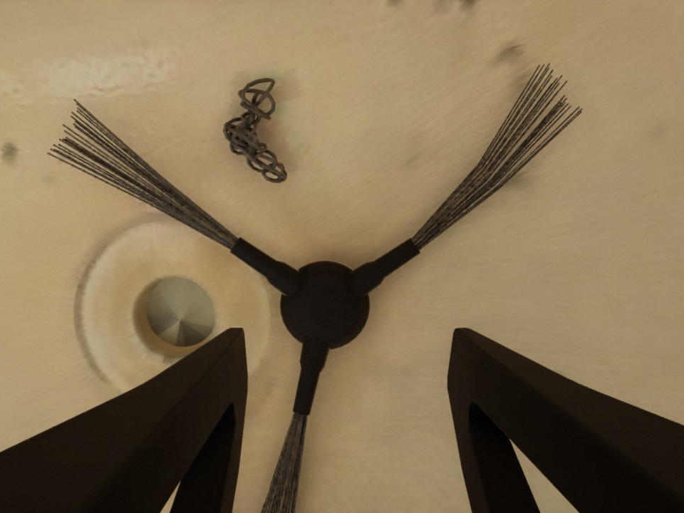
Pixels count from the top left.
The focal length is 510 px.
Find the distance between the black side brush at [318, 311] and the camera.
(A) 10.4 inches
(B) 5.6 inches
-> B
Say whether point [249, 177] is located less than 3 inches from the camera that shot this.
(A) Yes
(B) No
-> B
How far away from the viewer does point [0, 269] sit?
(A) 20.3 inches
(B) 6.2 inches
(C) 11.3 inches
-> B
